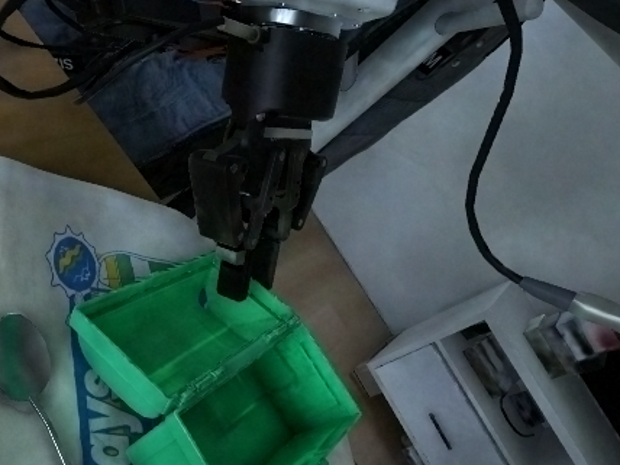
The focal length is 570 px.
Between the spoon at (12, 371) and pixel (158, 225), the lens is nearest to the spoon at (12, 371).
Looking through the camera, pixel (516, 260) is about 88 inches away.
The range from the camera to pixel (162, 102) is 22 inches.
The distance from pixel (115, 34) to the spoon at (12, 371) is 8 inches.
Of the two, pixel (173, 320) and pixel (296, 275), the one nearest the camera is pixel (173, 320).
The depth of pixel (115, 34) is 13 inches.
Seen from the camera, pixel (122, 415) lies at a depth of 13 inches.
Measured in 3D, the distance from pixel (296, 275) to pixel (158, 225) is 72 inches.
